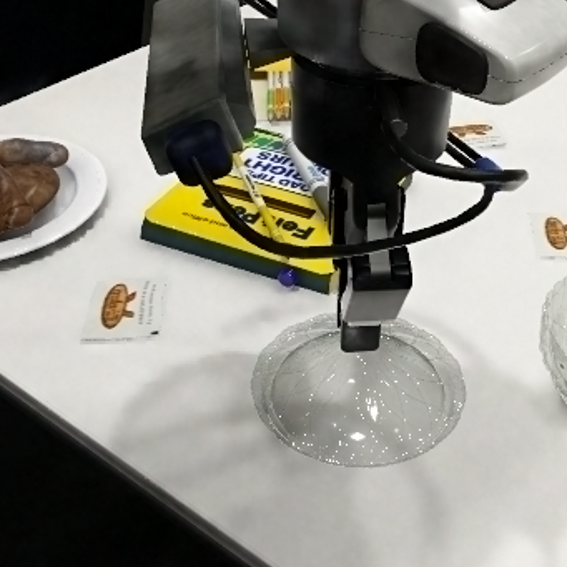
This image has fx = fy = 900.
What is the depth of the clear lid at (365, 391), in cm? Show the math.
Physical size ≈ 12.5 cm
Edge pixels: (251, 383), (465, 399)
Apparent size = √((465 − 251)² + (399 − 383)²) = 215 px
Distance from the camera = focal length × physical size ÷ apparent size = 900 × 12.5 ÷ 215 = 52.3 cm
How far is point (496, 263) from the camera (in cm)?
66.7
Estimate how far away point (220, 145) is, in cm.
32.7
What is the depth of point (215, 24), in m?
0.385
